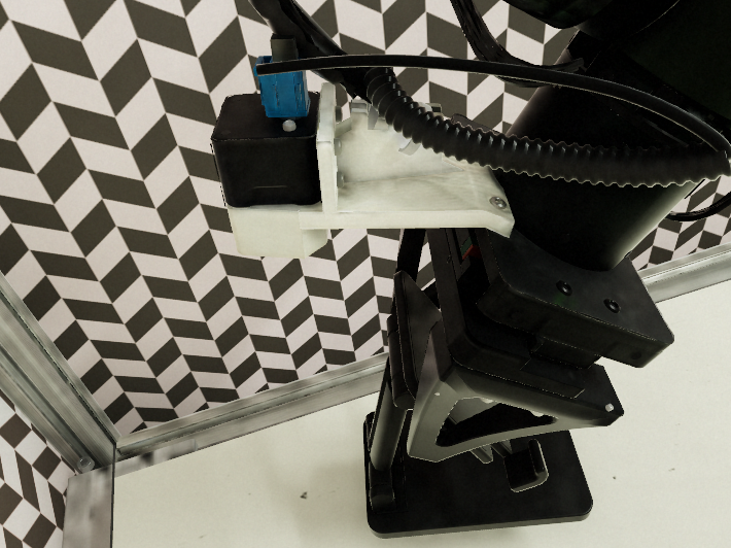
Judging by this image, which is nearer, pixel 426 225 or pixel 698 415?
pixel 426 225

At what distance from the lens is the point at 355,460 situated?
1.214ft

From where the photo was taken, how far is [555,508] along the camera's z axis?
0.954 feet

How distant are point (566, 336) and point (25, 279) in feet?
1.04

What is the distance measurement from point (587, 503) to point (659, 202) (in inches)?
7.24

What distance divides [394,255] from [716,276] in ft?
0.96

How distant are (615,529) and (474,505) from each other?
0.09 meters

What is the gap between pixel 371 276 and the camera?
1.425 feet

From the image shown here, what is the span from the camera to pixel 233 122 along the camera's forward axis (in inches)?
6.80

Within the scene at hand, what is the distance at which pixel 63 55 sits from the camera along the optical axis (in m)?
0.28

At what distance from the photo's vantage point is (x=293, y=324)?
442 mm

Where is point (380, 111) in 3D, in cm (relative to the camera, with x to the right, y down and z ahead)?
(0.4, -4.6, 16.3)

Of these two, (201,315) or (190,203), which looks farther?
(201,315)

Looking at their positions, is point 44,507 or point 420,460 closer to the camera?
point 420,460

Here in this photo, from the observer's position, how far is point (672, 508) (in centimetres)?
32.8

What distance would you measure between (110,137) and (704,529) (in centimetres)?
38.5

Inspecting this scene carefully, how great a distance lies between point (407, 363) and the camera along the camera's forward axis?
0.22m

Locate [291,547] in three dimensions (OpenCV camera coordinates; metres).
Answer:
(-0.042, 0.157, 0.335)

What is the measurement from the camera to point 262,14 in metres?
0.16

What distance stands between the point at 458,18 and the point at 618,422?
0.951 ft

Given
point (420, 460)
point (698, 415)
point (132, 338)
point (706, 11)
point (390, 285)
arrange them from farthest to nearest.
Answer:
point (390, 285) → point (132, 338) → point (698, 415) → point (420, 460) → point (706, 11)

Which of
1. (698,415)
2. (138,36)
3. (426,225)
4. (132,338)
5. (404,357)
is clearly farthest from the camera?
(132,338)

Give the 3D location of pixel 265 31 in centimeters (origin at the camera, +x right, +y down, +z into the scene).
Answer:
(-5.2, -12.6, 29.9)
